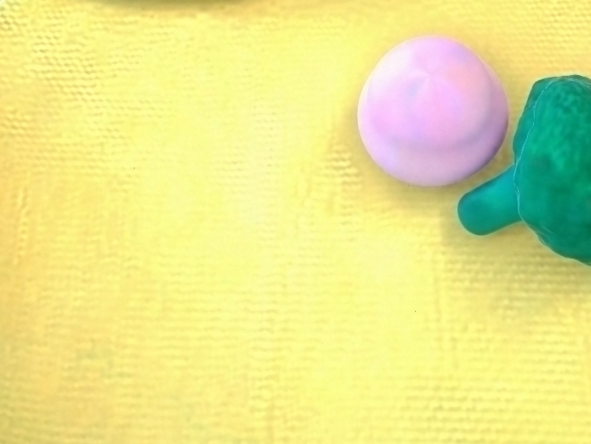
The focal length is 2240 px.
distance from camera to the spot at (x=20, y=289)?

0.648 metres

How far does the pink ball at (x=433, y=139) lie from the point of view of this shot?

0.622 metres

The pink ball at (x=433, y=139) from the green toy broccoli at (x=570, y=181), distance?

0.044 metres

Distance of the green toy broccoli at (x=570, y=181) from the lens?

0.598 metres

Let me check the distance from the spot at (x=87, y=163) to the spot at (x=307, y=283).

0.076 metres

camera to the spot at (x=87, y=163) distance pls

0.661 metres

